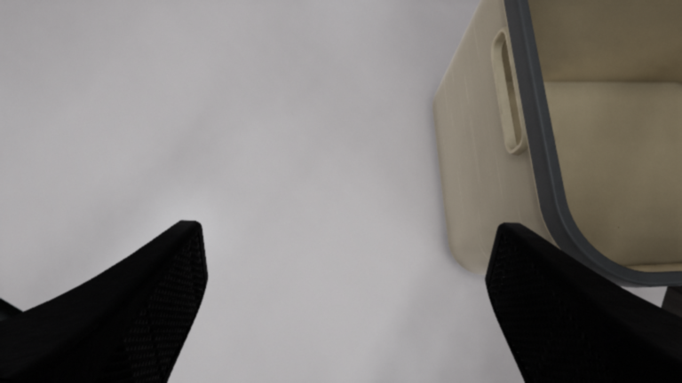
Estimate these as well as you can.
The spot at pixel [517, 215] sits 273 mm from the camera.
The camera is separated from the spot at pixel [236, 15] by 472 mm.
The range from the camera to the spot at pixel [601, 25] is 398 mm.
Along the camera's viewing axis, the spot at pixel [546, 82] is 484 mm out.
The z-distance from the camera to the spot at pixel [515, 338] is 104 mm.
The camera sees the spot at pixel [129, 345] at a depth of 81 mm.
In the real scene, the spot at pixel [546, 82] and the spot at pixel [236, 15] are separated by 354 mm, point to point.
